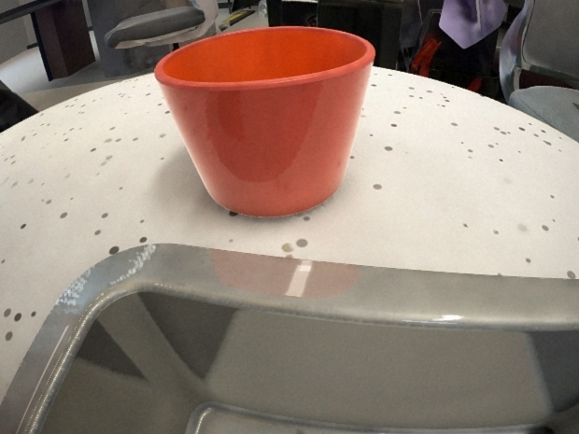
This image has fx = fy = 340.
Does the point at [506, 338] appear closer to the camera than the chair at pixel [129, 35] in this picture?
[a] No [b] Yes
b
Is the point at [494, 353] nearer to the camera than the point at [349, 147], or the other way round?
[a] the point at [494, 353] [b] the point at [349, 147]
a
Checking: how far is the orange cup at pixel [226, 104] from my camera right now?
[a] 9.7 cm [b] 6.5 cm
b
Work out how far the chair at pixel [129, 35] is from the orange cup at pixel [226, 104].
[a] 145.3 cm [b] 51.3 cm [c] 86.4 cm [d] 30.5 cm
a
